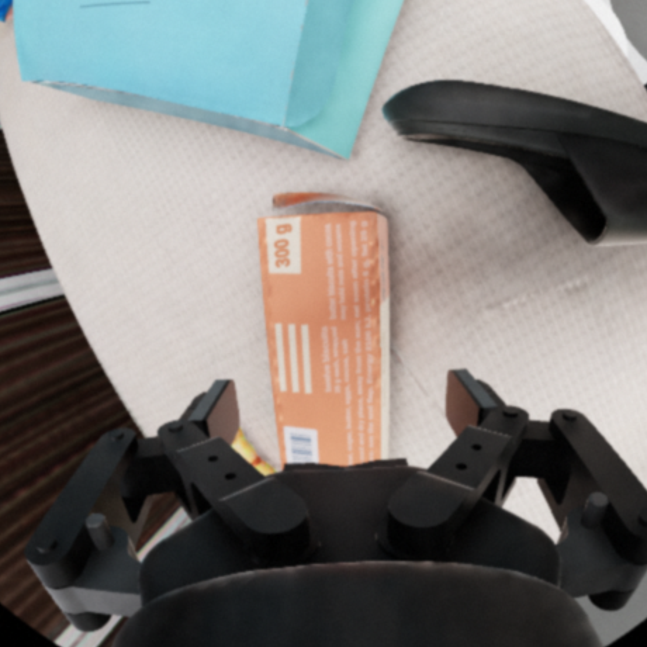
Compared with the spot at pixel 581,170, is the orange snack box seen at 338,357 closer to the camera?
No
How far from the camera would you say the spot at pixel 228,334 is?
About 34.5 centimetres
Compute the depth of the spot at pixel 184,16 in camera coordinates.
About 16.1 centimetres
Which sits closer to the camera, the spot at pixel 380,68 or the spot at pixel 184,336, in this frame?
The spot at pixel 380,68
Checking: how far is the spot at pixel 630,366 from my camera right now?
About 25.5 centimetres
So how far is the spot at pixel 630,366 from the orange snack box seen at 338,357?
About 24.5 centimetres
